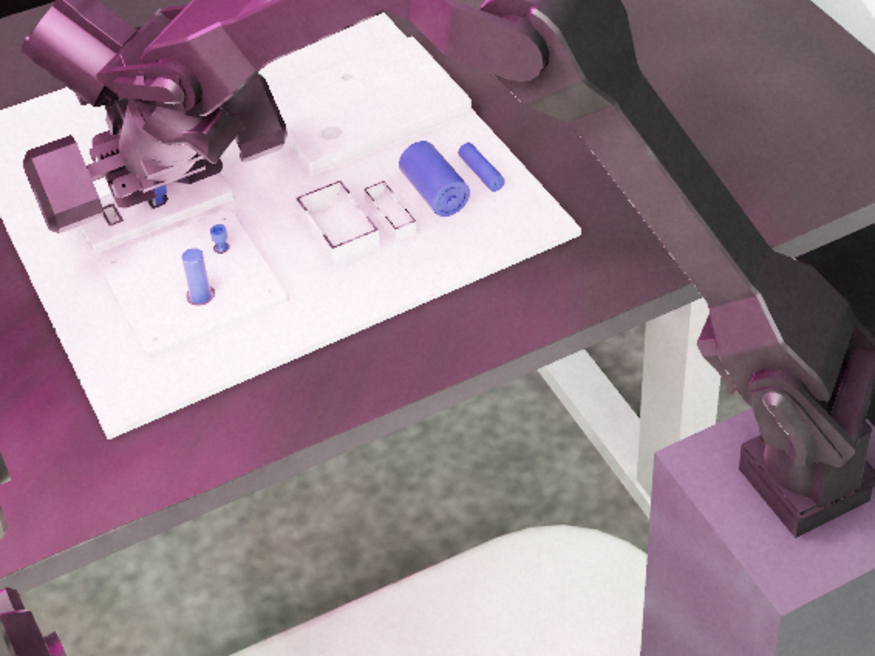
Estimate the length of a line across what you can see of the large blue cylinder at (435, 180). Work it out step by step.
Actual size ≈ 6.6 cm
Edges: (406, 146), (460, 209)
Apparent size = √((460 − 406)² + (209 − 146)²) = 83 px
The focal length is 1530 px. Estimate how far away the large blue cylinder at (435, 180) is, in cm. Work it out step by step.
Distance = focal length × actual size / apparent size = 1530 × 6.6 / 83 = 121.7 cm
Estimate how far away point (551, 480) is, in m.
1.976
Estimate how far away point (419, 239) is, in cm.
117.3
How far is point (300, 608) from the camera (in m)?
1.850
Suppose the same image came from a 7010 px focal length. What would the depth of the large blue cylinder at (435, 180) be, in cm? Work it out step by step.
Distance = focal length × actual size / apparent size = 7010 × 6.6 / 83 = 557.4 cm
